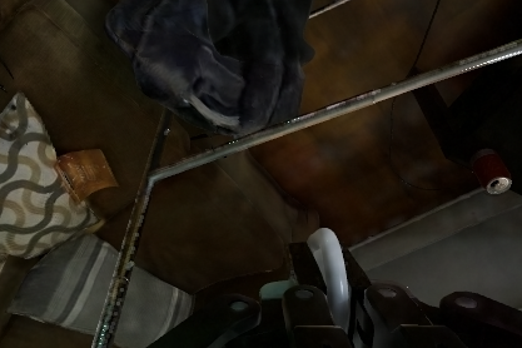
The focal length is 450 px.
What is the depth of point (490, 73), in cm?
129.1
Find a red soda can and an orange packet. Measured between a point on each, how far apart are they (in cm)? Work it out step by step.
Red soda can: at (491, 174), depth ≈ 112.4 cm
Orange packet: at (81, 178), depth ≈ 127.2 cm
Gap across the image ≈ 106.2 cm
Depth gap = 127.2 - 112.4 = 14.8 cm
Straight-line distance = √(gap across the image² + depth gap²) = √(106.2² + 14.8²) = 107.2 cm
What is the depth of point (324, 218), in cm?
202.3
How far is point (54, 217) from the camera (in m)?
1.257
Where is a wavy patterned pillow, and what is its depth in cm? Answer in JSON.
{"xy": [5, 164], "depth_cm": 113.5}
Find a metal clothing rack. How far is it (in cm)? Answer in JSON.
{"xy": [113, 309], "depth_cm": 59.5}
